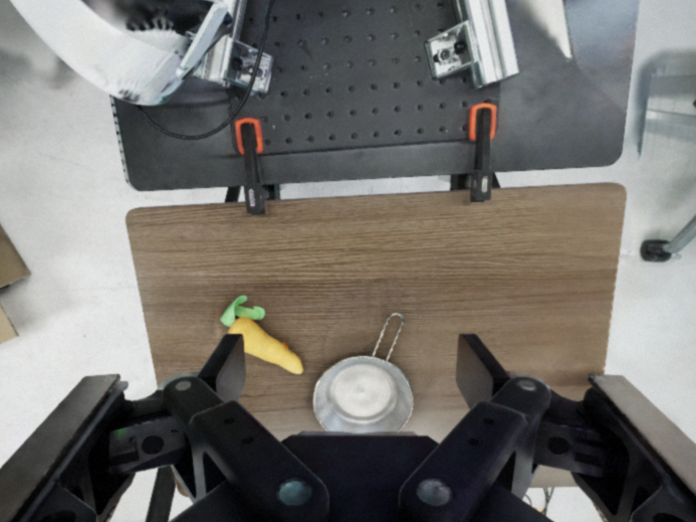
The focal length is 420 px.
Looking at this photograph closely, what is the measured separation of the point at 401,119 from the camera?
0.48 meters

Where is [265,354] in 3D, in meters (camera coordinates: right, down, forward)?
(-0.107, 0.122, 0.538)

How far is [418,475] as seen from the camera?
80 millimetres

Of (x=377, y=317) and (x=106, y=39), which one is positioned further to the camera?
(x=377, y=317)

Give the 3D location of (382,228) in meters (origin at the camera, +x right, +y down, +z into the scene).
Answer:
(0.043, -0.041, 0.529)

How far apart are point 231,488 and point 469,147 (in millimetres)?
482

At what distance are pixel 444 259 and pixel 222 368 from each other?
1.437 feet

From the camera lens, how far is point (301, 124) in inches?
18.92

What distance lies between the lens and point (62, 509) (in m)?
0.07

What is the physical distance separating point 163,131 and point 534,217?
43.5 centimetres

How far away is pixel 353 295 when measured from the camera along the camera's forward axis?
1.810 ft

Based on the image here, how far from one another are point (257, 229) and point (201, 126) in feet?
0.46

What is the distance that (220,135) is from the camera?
1.628ft

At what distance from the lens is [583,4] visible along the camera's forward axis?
18.11 inches

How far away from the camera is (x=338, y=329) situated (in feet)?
1.85

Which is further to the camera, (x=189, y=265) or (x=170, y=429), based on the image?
(x=189, y=265)

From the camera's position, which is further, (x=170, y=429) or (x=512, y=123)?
(x=512, y=123)
